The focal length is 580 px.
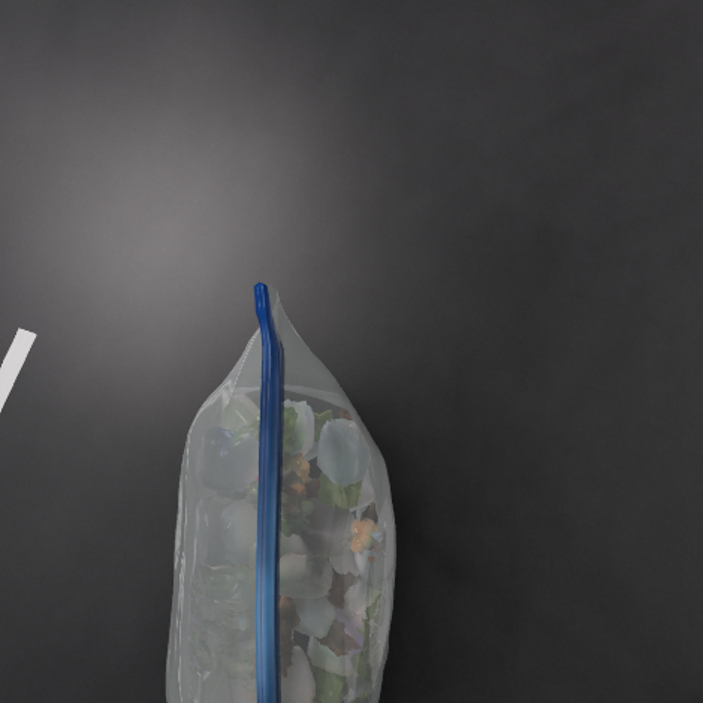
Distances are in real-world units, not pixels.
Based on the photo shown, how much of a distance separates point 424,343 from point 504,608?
12.8cm

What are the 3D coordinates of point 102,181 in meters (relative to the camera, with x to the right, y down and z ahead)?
(-0.119, -0.081, 0.268)

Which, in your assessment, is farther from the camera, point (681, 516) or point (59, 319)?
point (681, 516)

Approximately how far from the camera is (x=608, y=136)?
29.0 centimetres

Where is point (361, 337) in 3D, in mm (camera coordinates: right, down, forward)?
(4, -7, 277)

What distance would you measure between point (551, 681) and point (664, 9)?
1.065 ft

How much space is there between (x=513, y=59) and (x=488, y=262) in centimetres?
10.0

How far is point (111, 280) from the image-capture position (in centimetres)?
26.8

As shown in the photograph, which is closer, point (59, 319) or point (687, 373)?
point (59, 319)

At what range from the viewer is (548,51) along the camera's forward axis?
0.29 metres

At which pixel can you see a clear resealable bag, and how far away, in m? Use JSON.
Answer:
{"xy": [295, 602], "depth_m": 0.143}

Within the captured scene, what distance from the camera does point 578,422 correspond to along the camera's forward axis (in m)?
0.28

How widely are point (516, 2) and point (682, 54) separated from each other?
0.277 ft

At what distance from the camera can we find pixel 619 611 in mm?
284

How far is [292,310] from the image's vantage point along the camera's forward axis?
275 millimetres

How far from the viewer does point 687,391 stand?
0.29 m

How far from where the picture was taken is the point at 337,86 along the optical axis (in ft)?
0.92

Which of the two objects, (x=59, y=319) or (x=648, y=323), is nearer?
(x=59, y=319)
